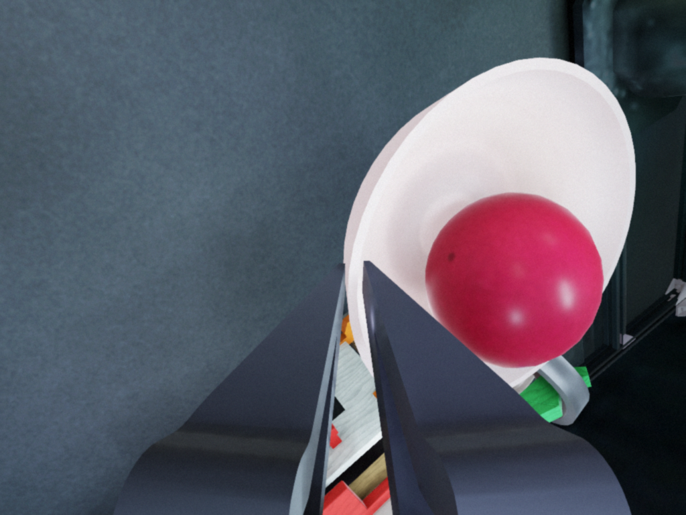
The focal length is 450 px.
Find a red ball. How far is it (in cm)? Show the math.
Position in the image: (482, 264)
Edges: (450, 219), (582, 336)
Span in the image = √((582 - 450)² + (336 - 219)²) = 176 px
True span ≈ 4.7 cm
Distance = focal length · true span / span in the image = 450 · 4.7 / 176 = 12.0 cm
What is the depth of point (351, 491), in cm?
25.8
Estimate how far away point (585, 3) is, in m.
0.377
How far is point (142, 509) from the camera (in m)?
0.049
